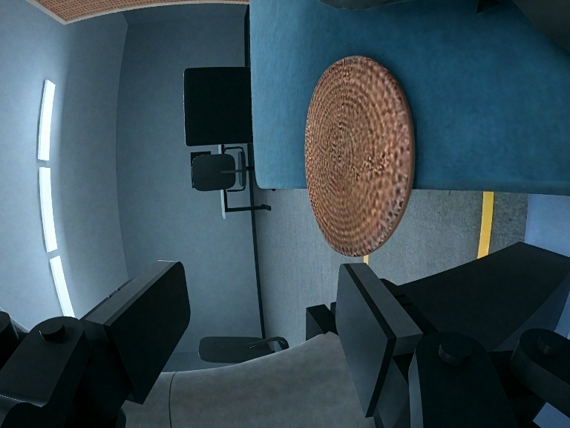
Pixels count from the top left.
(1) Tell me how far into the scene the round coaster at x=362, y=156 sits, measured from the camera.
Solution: 6.3 inches
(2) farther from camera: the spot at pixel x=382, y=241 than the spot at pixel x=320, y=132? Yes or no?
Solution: No
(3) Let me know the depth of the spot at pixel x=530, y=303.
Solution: 7.0 inches
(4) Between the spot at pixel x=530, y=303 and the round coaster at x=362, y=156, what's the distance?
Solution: 10.0 inches
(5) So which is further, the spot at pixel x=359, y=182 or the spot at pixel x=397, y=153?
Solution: The spot at pixel x=359, y=182
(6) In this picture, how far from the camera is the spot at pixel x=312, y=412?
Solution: 5.4 inches
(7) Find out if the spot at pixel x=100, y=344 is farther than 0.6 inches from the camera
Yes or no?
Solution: Yes
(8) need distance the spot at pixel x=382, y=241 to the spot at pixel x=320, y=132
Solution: 4.6 inches
